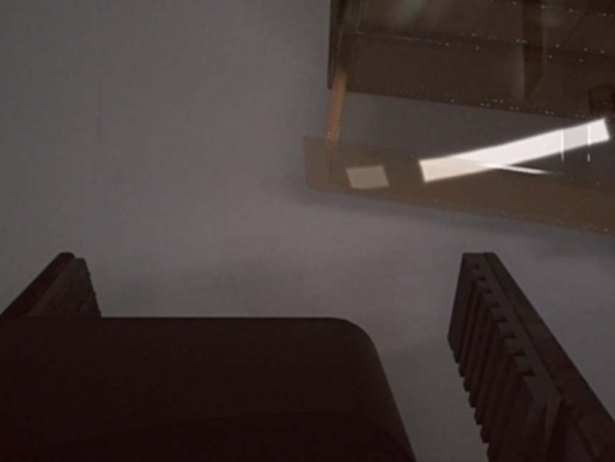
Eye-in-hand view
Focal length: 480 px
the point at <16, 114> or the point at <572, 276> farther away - The point at <16, 114>
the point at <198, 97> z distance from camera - 0.20m
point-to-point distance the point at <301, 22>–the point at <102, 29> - 0.09m
